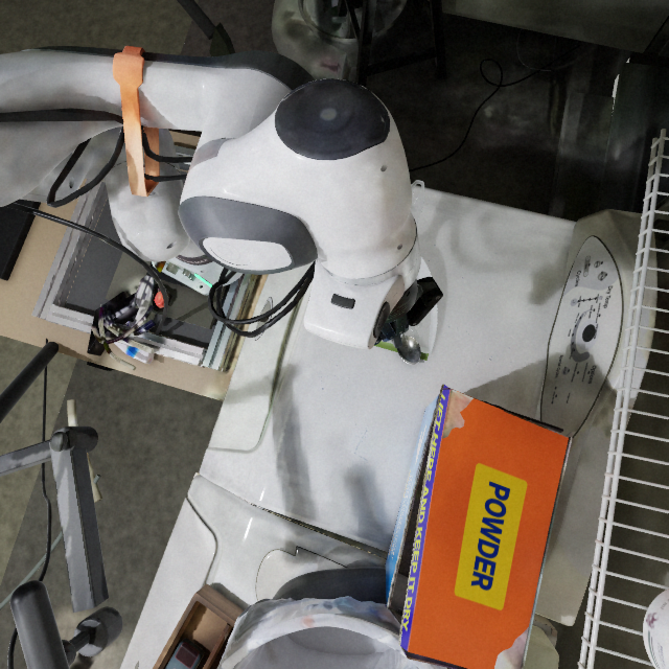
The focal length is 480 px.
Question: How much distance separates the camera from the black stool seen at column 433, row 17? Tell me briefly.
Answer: It's 1724 mm away.

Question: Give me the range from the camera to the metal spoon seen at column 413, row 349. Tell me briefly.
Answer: That's 877 mm.

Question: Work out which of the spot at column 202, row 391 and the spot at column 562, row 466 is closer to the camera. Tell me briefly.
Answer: The spot at column 562, row 466.

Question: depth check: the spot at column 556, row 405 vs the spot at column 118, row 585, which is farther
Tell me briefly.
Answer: The spot at column 118, row 585, it's more distant.

